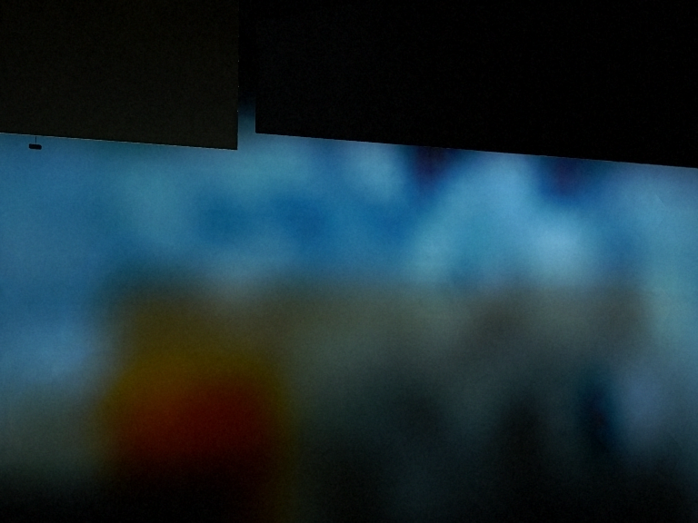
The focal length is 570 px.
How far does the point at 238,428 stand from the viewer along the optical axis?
0.709 metres

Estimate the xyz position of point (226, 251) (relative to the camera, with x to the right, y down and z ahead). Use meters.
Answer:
(-0.155, -0.012, 0.727)

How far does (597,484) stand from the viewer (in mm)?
842

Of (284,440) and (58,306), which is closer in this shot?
(58,306)

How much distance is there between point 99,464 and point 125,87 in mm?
455

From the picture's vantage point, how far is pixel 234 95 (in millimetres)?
749

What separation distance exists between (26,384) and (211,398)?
0.206m

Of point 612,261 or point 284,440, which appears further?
point 612,261

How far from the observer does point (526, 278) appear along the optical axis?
0.844m

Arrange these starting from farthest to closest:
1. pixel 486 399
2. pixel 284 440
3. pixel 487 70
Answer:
pixel 487 70 > pixel 486 399 > pixel 284 440

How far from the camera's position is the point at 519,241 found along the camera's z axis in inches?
33.33

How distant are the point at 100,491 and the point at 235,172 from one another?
0.414 metres

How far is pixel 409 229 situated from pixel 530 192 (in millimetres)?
207

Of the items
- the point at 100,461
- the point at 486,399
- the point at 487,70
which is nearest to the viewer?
the point at 100,461

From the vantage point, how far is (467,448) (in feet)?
2.594

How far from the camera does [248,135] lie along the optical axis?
2.461 ft

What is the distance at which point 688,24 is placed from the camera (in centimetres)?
98.0

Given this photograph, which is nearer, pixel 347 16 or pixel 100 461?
pixel 100 461

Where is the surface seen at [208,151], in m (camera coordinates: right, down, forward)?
(-0.180, -0.142, 0.734)

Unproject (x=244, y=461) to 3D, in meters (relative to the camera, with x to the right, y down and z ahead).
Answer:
(-0.129, 0.248, 0.707)

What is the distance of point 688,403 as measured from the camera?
2.959 feet

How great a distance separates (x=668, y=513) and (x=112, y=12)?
1.059 meters

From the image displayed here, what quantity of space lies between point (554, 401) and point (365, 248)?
361 mm
